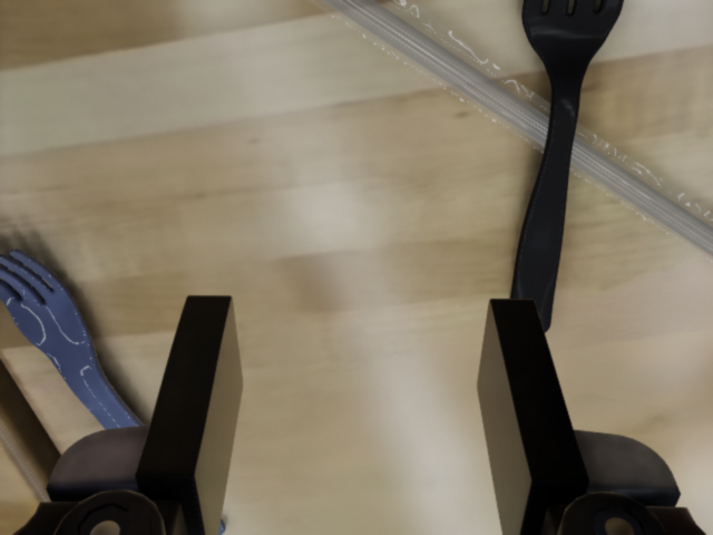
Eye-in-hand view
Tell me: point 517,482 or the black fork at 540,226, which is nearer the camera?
Point 517,482.
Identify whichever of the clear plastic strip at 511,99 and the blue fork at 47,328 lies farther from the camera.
The blue fork.
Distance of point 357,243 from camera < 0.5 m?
Yes.
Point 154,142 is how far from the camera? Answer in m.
0.225 m.
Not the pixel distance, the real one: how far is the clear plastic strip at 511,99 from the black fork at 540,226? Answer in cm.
4.6 cm.
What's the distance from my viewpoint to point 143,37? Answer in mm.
206 mm.
